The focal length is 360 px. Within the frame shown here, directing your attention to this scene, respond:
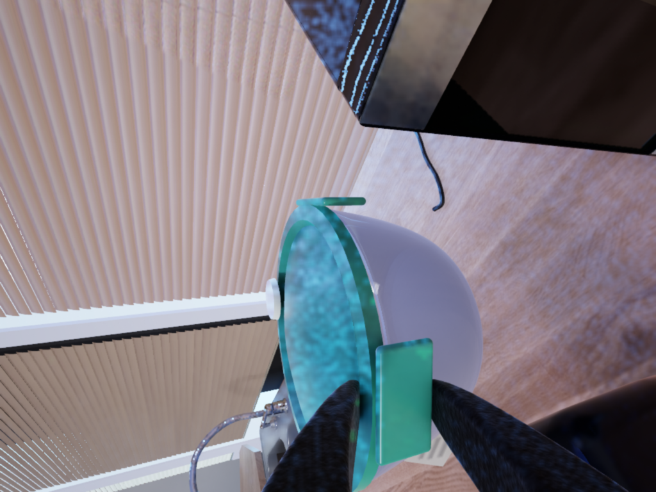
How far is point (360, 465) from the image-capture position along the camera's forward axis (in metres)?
0.14

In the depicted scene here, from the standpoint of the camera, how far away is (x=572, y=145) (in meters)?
0.20

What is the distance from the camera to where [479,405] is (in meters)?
0.11

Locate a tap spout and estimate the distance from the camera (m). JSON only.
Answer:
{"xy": [226, 422], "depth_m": 1.160}

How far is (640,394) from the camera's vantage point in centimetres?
18.9

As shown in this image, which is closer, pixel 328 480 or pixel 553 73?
pixel 328 480

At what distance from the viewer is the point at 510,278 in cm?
37.6

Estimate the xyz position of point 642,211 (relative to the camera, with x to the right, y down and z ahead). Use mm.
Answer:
(233, -25, 269)

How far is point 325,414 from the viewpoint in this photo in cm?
10.5

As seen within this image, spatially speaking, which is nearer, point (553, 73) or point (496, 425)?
point (496, 425)

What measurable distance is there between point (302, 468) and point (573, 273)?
1.065 feet

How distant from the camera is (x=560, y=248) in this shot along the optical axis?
0.33 m

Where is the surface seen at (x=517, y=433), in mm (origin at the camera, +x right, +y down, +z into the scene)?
(49, 48, 93)

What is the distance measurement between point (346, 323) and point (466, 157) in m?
0.35

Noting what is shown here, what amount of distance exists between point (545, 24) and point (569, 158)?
221 mm

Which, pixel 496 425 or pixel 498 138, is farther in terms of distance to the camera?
pixel 498 138

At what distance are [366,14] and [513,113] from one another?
84 mm

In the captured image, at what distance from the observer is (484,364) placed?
41.2 centimetres
